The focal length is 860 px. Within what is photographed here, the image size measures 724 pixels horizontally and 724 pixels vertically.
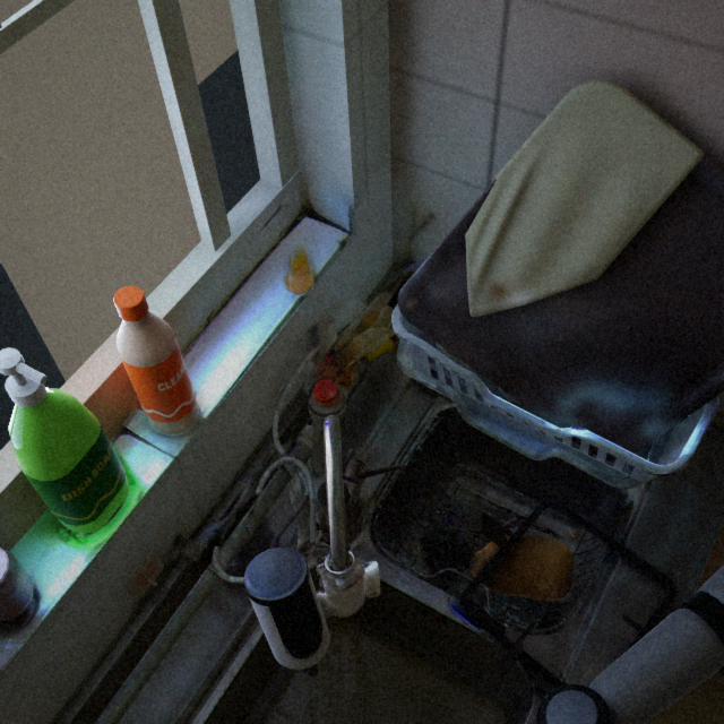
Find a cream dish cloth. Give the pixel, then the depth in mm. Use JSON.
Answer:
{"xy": [629, 149], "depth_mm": 927}

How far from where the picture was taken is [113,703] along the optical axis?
3.172ft

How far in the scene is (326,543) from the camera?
1190mm

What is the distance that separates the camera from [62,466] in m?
0.835

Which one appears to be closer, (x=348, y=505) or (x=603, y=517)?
(x=348, y=505)

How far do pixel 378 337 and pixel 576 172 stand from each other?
1.289 ft

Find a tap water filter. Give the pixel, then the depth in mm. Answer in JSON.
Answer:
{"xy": [293, 626], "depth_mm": 839}

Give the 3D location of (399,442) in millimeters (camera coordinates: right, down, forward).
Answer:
(56, 120, 1284)

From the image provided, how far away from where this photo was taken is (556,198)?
3.200ft

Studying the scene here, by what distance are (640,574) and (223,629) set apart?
0.556 metres

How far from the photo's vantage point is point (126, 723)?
3.482 feet

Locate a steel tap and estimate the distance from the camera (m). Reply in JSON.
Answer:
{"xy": [347, 487], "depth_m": 1.119}

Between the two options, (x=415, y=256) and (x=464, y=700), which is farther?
(x=415, y=256)

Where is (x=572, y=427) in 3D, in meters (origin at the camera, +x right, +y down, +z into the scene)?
(0.277, 0.085, 1.134)

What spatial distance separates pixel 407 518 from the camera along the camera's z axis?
137.0 centimetres

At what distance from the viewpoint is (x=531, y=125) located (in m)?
1.028

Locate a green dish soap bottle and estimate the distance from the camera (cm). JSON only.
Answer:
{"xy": [88, 467], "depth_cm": 87.1}

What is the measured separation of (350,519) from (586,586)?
0.326 metres

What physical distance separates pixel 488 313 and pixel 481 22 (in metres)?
0.338

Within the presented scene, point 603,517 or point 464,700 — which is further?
point 603,517

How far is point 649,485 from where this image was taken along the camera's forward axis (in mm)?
1226
